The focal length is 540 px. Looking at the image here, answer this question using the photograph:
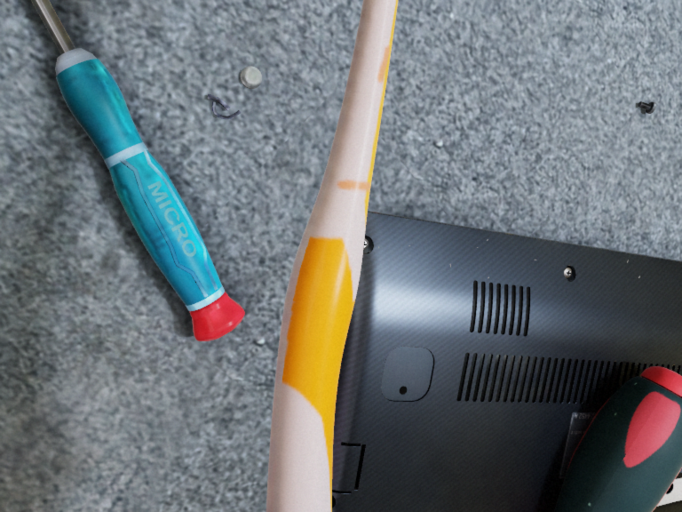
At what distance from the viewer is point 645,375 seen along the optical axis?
19.1 cm

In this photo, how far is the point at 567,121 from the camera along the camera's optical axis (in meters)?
0.201

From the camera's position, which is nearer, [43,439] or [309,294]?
[309,294]

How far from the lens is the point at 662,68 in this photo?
21.3cm

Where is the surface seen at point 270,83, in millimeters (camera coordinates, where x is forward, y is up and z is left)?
(162, 52, 21)

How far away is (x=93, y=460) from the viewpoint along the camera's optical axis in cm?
16.0

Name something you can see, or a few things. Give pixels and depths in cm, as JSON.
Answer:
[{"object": "teal screwdriver", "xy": [167, 241], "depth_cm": 14.4}]

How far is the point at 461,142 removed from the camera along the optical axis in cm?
18.7

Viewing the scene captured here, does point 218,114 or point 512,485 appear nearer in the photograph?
point 218,114

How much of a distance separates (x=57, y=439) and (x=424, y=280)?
11.9 centimetres

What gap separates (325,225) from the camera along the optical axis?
0.265ft

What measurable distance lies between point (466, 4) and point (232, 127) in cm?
9.0

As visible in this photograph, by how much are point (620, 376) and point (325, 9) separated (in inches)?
6.59

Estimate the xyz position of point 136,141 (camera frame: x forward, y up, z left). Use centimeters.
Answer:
(14.2, 3.0, 5.4)

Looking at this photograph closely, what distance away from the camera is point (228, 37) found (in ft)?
0.510

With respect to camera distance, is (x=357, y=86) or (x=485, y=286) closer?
(x=357, y=86)

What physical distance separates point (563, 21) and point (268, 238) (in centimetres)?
13.3

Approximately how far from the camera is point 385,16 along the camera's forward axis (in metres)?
0.079
